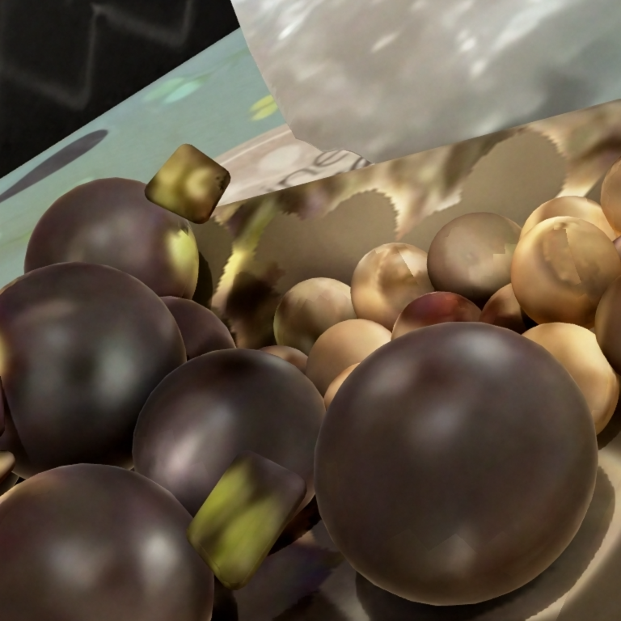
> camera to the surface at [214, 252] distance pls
~463 mm
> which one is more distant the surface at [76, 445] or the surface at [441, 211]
The surface at [441, 211]
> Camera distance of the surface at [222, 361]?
~350 mm
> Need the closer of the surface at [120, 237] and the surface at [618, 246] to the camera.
The surface at [618, 246]
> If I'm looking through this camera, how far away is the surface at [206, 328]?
~409 mm
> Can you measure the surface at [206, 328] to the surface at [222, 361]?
~60 mm
